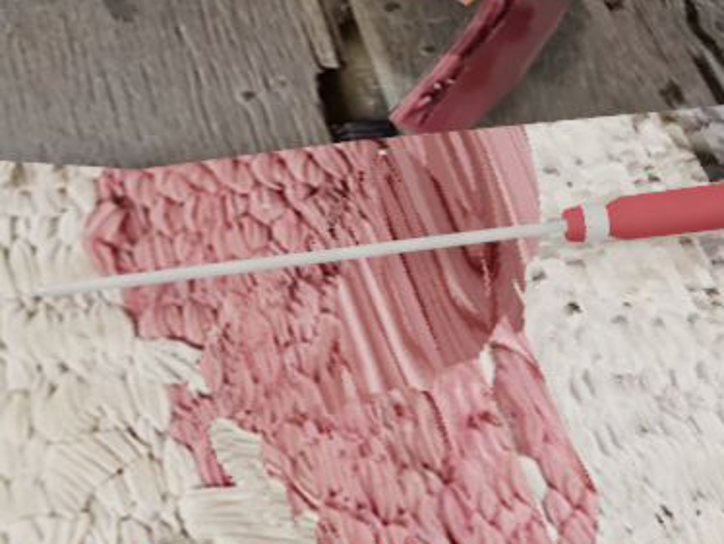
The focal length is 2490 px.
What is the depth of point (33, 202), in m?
0.753
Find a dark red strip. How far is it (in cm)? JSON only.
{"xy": [461, 80], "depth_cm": 82.7}
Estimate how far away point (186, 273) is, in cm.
72.5
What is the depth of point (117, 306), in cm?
72.2
